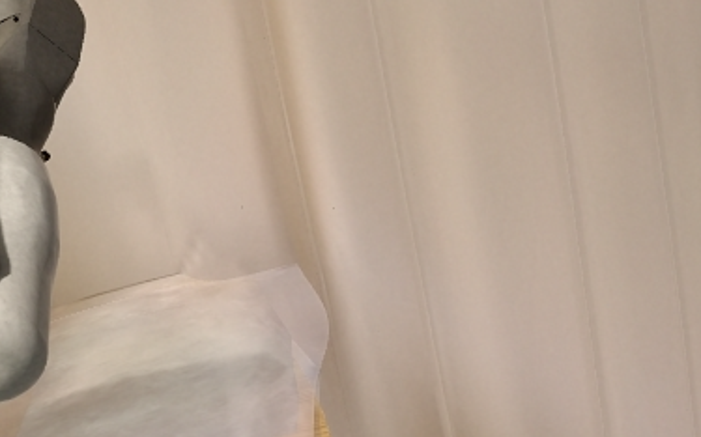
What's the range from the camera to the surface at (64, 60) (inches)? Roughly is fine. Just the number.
42
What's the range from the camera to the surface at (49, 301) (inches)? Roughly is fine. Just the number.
35
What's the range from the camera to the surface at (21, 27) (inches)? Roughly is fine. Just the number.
42
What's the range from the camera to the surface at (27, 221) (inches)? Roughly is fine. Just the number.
36
